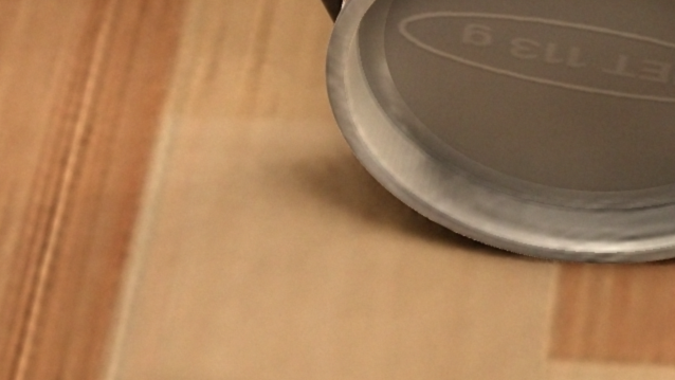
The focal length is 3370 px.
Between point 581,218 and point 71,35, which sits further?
point 71,35

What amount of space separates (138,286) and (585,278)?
2.43 inches

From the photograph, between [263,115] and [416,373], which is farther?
[263,115]

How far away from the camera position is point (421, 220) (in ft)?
1.533

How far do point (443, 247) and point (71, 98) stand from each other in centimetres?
6.2

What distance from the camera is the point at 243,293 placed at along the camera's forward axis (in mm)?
462

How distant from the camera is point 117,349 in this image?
0.458m

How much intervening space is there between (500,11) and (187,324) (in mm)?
64

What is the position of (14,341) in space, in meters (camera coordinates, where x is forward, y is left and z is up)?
(0.461, 0.044, -0.021)

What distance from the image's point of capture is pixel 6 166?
18.91 inches

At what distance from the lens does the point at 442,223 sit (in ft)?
1.498

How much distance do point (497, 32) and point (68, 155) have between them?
75 mm

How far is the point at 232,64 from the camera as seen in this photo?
48.9 cm

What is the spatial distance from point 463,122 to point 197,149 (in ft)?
0.151

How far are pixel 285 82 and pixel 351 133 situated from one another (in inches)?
1.67

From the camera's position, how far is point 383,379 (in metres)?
0.451

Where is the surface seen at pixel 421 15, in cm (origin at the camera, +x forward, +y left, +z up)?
(43.7, -1.1, 2.3)

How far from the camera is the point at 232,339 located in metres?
0.457

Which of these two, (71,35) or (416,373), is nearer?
(416,373)

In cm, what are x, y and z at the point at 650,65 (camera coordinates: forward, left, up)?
(43.8, -4.1, 1.6)

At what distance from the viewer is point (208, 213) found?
0.472 m
